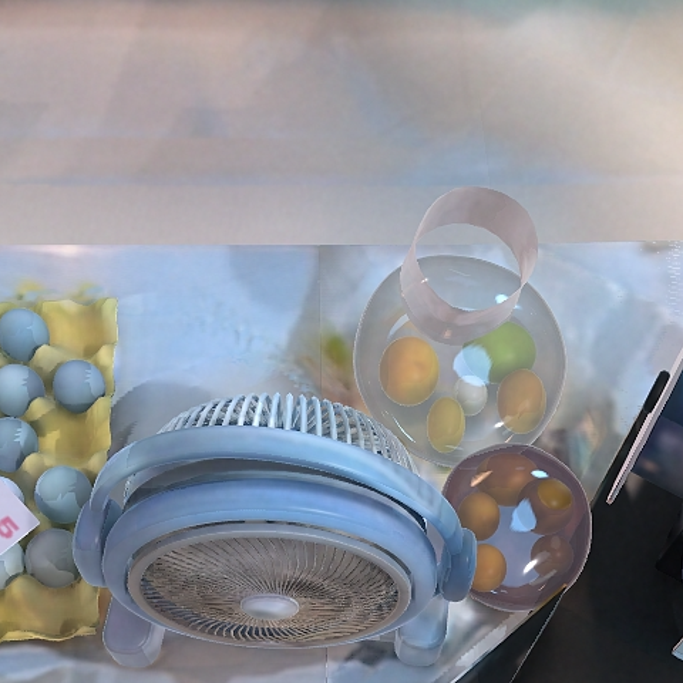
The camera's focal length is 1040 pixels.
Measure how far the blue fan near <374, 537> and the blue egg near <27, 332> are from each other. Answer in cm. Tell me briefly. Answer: 39.6 centimetres or so.
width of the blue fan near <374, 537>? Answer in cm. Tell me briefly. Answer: Probably around 25.0 centimetres.
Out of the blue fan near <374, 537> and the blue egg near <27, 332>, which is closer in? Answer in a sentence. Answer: It's the blue fan.
